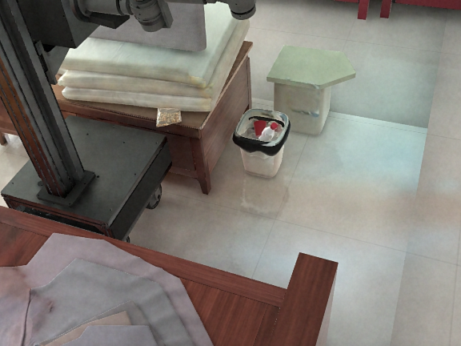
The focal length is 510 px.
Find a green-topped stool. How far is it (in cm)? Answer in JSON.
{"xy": [310, 82], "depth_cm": 252.8}
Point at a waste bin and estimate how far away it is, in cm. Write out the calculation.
Pixel: (263, 159)
Edge pixels: (250, 173), (267, 109)
Size in the image = √((267 - 250)² + (173 - 109)²) = 66 px
Real size ≈ 33.6 cm
Distance from the camera = focal length · real size / size in the image = 510 · 33.6 / 66 = 259.6 cm
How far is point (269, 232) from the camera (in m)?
2.35
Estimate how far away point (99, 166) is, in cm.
213.9
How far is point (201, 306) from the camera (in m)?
1.72
